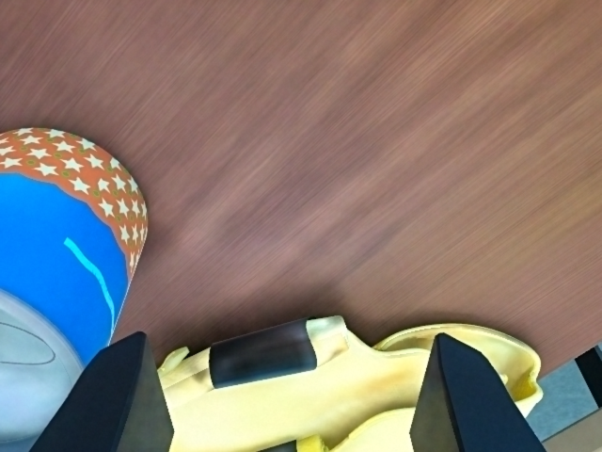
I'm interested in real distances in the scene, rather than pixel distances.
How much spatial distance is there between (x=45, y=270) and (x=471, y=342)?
0.157m

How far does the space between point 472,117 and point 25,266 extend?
133mm

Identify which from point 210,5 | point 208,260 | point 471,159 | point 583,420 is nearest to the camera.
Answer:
point 210,5

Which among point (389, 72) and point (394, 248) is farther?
point (394, 248)

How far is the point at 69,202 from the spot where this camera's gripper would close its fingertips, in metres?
0.080

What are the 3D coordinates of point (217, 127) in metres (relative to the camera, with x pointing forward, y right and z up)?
(0.201, -0.026, 0.030)

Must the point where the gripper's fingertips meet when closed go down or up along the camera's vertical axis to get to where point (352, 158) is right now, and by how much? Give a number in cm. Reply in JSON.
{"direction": "up", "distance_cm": 5.2}

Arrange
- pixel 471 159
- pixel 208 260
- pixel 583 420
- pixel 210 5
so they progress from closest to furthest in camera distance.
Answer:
1. pixel 210 5
2. pixel 471 159
3. pixel 208 260
4. pixel 583 420

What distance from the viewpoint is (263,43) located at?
187 millimetres

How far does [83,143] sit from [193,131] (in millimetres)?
33

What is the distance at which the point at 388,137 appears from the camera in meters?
0.203

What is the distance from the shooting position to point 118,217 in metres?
0.189

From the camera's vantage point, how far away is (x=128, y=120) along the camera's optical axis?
7.85 inches

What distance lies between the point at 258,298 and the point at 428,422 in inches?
4.84

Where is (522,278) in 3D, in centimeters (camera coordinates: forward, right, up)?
(23.2, 7.9, -1.9)

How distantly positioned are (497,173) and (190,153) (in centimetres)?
9.8

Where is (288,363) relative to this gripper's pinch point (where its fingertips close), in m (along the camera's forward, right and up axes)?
(0.090, -0.002, -0.016)

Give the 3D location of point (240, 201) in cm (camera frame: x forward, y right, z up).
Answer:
(21.5, -2.0, 0.8)

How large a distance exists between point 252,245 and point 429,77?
0.081 meters

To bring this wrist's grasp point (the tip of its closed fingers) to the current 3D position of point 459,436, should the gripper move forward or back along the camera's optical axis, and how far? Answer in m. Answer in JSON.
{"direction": "back", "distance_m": 0.030}

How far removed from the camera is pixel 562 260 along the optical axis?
228mm

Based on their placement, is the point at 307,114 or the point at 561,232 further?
the point at 561,232

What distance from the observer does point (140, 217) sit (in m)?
0.207

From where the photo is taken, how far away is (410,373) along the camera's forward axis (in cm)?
23.8

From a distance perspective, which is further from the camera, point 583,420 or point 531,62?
point 583,420

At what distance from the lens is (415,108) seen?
0.198 metres

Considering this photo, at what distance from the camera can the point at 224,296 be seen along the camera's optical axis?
236 millimetres
